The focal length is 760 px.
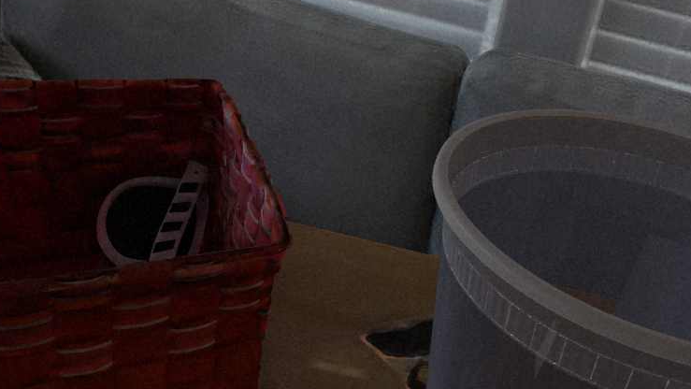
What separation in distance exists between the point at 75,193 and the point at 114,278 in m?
0.144

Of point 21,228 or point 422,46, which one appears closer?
point 21,228

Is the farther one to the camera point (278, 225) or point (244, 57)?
point (244, 57)

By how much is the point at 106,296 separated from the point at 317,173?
1.087 metres

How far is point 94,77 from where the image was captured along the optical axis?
1.410m

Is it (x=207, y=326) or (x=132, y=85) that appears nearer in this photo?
(x=207, y=326)

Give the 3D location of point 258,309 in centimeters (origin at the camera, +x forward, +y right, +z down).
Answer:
(26.2, -2.8, 3.8)

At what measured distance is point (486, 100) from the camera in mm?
1188

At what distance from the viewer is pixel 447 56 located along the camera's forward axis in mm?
1227

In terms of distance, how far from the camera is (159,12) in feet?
4.407

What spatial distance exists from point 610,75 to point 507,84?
16.8 centimetres

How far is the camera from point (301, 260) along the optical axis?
389 mm

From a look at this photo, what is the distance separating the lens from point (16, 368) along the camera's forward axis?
0.237m

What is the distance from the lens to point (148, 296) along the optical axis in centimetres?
23.6

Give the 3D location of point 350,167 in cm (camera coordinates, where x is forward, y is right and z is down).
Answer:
(129.5, 0.9, -4.6)

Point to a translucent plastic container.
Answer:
(655,369)

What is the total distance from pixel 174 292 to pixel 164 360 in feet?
0.101

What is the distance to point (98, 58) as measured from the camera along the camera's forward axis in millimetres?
1398
